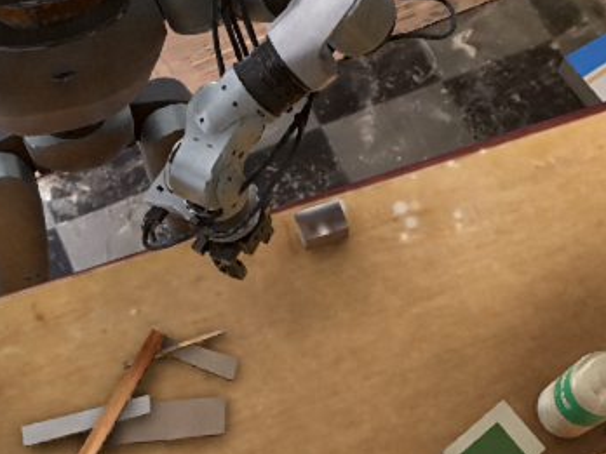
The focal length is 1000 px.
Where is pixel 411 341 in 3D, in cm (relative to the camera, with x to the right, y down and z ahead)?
(11.9, 12.6, 108.4)

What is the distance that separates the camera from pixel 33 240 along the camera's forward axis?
129.7 cm

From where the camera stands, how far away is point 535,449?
0.93 m

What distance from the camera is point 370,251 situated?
1122 mm

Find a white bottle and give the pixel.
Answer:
[573,413]

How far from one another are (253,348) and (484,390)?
10.01 inches

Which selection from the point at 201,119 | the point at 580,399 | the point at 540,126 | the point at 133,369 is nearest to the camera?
the point at 201,119

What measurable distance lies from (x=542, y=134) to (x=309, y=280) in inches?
13.38

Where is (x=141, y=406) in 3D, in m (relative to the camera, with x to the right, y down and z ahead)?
(-0.164, 0.183, 1.025)

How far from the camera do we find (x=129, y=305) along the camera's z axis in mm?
1084

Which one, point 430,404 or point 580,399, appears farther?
point 430,404

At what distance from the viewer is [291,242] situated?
3.677ft

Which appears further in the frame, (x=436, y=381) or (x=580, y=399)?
(x=436, y=381)

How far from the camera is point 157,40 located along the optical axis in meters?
0.95

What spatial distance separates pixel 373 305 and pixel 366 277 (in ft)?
0.11

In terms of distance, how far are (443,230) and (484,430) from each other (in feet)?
0.90

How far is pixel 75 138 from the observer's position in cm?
122.4

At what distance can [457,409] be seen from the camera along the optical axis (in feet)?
3.47
